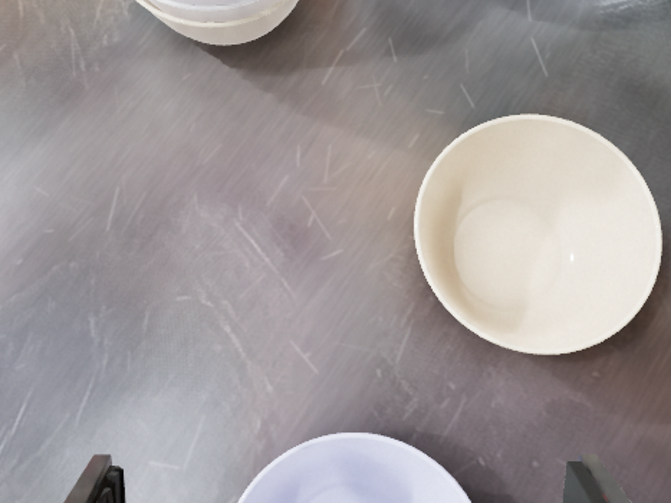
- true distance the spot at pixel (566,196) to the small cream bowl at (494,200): 1.2 in.
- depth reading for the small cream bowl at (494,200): 12.2 in.
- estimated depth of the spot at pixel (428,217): 11.2 in.
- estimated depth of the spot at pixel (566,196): 11.9 in.
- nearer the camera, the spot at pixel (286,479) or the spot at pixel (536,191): The spot at pixel (286,479).
